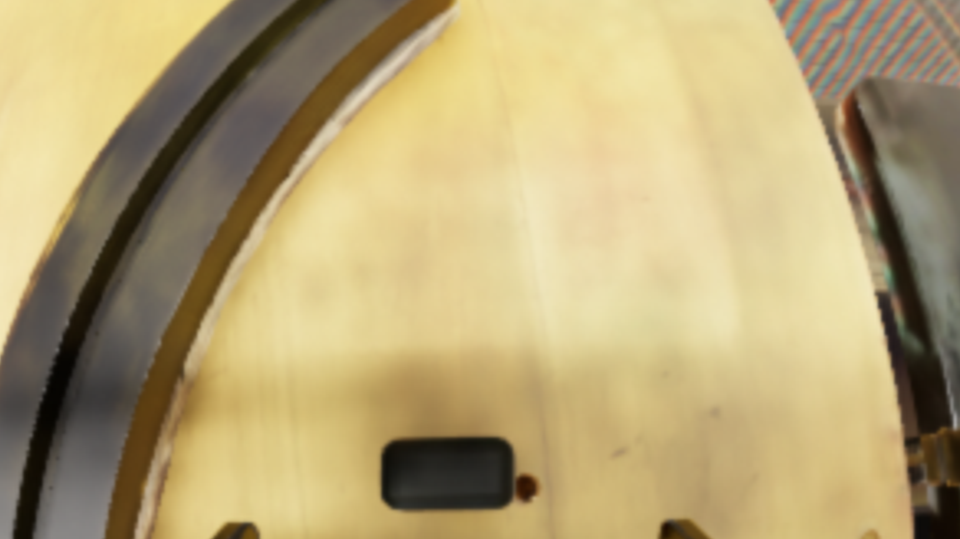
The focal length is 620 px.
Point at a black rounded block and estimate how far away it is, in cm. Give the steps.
Location: (422, 478)
Edges: (382, 474), (515, 474)
Span in the image = 515 - 382 = 133 px
True span ~ 2.7 cm
Depth = focal length * true span / span in the image = 620 * 2.7 / 133 = 12.6 cm
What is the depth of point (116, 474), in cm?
16.4
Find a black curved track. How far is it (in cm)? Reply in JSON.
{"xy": [123, 402], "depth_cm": 16.9}
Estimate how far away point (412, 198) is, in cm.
21.7
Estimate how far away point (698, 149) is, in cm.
21.9
